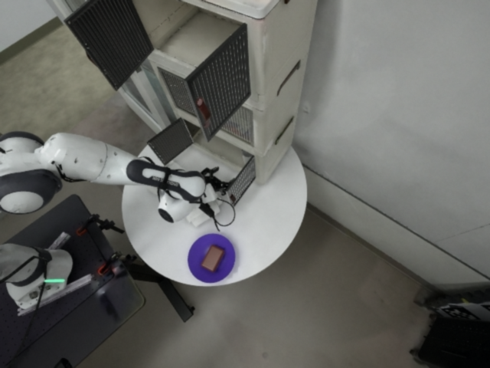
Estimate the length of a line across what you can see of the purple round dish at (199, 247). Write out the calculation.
Physical size ≈ 19.7 cm
Opposite edges: (211, 234), (211, 282)
Size in pixels = 282 - 234 = 48 px
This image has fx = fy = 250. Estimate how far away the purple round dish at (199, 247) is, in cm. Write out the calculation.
Distance = focal length · physical size / size in pixels = 250 · 19.7 / 48 = 102.6 cm
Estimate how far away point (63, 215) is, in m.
1.102
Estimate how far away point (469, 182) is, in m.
0.824
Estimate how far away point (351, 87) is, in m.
0.840
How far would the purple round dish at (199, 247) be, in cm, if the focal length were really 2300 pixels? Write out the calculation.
Distance = focal length · physical size / size in pixels = 2300 · 19.7 / 48 = 944.0 cm
